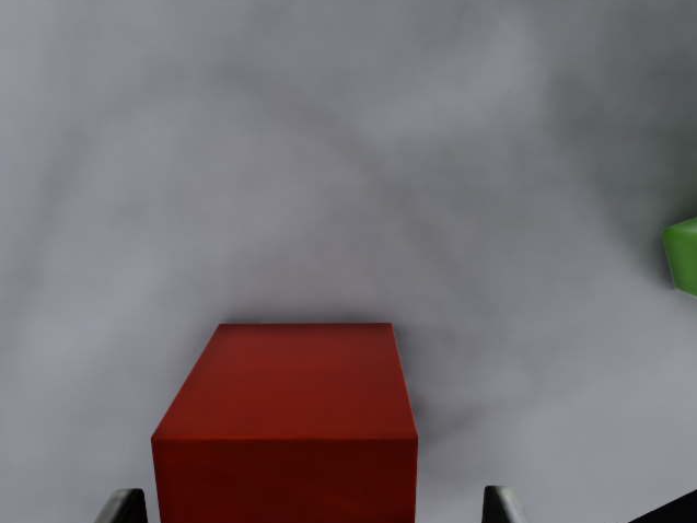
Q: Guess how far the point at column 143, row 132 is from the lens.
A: about 4.9 inches
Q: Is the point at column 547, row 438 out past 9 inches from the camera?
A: no
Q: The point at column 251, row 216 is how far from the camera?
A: about 5.2 inches
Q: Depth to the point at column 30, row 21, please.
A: about 4.6 inches
